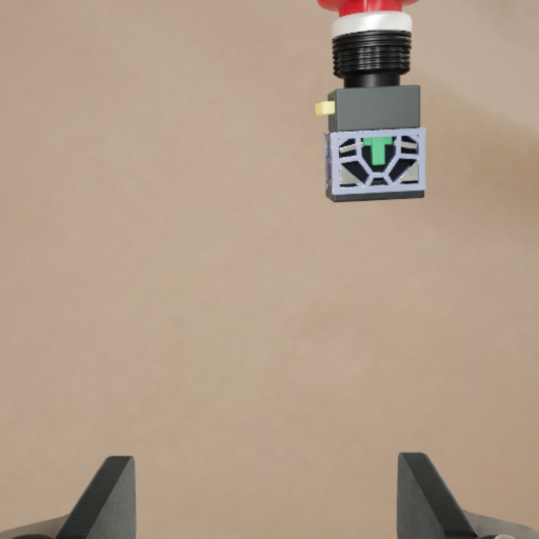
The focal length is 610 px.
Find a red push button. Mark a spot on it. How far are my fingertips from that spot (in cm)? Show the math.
Where the fingertips would meet: pixel (266, 486), depth ≈ 14.4 cm
Red push button: pixel (363, 131), depth ≈ 22.2 cm
Ahead = object depth - fingertip depth = 22.2 - 14.4 = 7.8 cm
Right of the fingertips ≈ 3.5 cm
Down from the fingertips ≈ -10.2 cm
Total distance = √(ahead² + right² + down²) = √(7.8² + 3.5² + (-10.2)²) = 13.3 cm
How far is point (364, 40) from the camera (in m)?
0.21
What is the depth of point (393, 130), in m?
0.22
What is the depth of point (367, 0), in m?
0.21
